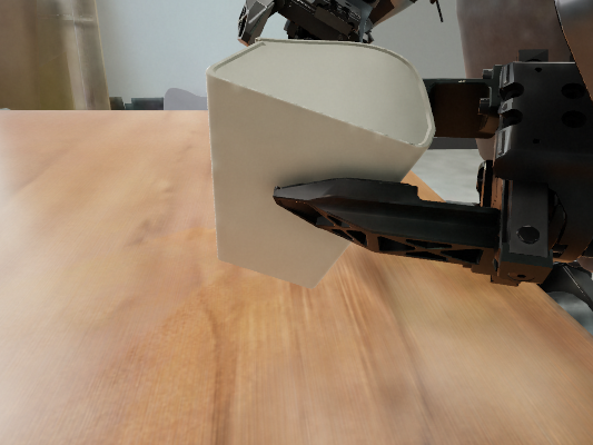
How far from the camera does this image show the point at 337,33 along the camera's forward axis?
0.996ft

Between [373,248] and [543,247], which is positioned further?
[373,248]

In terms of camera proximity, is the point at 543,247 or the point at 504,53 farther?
the point at 504,53

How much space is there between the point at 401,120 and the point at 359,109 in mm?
13

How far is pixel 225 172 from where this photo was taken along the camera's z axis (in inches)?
6.19

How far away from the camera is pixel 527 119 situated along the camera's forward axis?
10.6cm

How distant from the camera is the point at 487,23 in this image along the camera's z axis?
0.374 meters

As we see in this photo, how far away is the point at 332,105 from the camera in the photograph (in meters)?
0.115

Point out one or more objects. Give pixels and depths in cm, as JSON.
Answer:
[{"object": "pale grey oblong block", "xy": [315, 102], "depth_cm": 11.5}]

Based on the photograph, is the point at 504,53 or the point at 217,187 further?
the point at 504,53

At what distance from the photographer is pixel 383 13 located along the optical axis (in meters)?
0.538

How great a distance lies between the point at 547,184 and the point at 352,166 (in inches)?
2.19

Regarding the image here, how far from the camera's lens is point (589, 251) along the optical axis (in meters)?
0.114

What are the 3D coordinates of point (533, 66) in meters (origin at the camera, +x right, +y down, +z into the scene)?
(0.069, -0.045, 0.114)

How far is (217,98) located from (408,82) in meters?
0.058

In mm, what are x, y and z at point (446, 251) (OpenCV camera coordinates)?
(49, 10, 129)

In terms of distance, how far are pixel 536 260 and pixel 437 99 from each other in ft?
0.244

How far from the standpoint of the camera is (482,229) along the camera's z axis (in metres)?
0.120
